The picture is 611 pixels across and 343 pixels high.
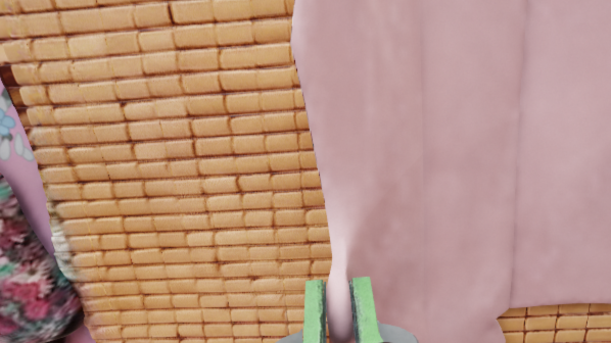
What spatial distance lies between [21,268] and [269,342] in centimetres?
29.5

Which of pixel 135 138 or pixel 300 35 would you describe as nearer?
pixel 300 35

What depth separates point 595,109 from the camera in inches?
13.19

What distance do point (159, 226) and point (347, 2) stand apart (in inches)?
14.72

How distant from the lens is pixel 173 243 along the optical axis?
1.485ft

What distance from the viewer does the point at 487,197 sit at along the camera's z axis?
34.2 centimetres

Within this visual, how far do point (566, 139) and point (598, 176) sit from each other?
0.178 ft

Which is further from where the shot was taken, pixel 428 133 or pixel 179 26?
pixel 179 26

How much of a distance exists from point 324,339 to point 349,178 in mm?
68

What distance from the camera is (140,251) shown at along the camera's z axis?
1.518 feet

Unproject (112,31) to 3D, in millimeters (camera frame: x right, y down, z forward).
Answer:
(-184, -135, 382)

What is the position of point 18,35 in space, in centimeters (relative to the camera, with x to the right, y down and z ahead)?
(-27.6, -13.2, 39.3)

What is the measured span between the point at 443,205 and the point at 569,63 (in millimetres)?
186

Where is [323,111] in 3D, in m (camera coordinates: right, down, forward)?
(0.007, -0.023, 0.142)

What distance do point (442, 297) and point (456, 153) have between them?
0.435ft

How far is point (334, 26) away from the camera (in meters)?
0.14

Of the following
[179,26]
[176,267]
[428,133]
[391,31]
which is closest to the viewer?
[391,31]

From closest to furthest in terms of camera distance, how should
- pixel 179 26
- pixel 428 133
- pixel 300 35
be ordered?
pixel 300 35
pixel 428 133
pixel 179 26

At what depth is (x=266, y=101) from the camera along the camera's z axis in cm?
38.4

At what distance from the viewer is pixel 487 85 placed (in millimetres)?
305

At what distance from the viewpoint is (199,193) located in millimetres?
427

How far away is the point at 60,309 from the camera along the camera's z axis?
1.531 ft
